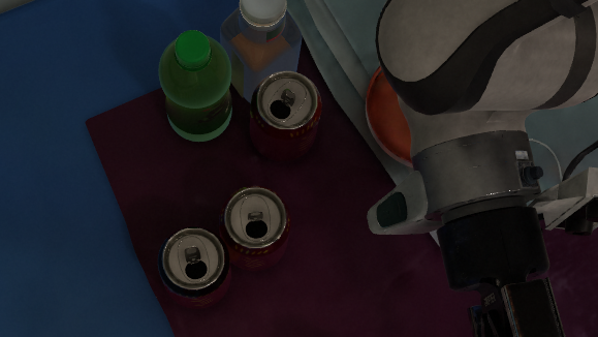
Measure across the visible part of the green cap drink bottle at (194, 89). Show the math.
Actual size: about 5.9 cm
Edges: (164, 93), (230, 85)
Size in pixels = sqrt((230 - 164)^2 + (93 - 85)^2) = 66 px
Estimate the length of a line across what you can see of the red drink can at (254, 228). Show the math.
Actual size: about 6.4 cm
Edges: (218, 228), (290, 228)
Size in pixels = 290 - 218 = 72 px
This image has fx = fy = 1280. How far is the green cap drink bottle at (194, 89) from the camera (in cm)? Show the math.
Depth = focal length * actual size / size in pixels = 1280 * 5.9 / 66 = 114.4 cm
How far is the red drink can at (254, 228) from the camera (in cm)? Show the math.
Depth = focal length * actual size / size in pixels = 1280 * 6.4 / 72 = 113.8 cm
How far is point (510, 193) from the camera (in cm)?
92.4
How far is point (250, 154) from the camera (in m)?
1.265
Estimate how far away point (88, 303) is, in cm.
123.8
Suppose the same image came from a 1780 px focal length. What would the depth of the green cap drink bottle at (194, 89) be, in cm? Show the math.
Depth = focal length * actual size / size in pixels = 1780 * 5.9 / 66 = 159.1 cm
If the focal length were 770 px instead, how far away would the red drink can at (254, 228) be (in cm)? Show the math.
Depth = focal length * actual size / size in pixels = 770 * 6.4 / 72 = 68.4 cm
